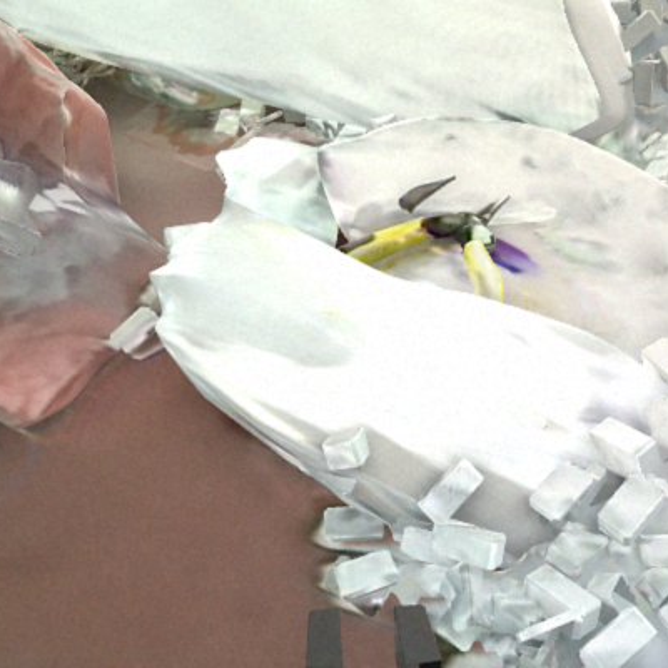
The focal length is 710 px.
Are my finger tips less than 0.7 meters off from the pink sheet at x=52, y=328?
Yep.
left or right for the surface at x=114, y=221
I'd say left.
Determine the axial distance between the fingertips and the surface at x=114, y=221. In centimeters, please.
Roughly 26.4 centimeters ahead of the tips.
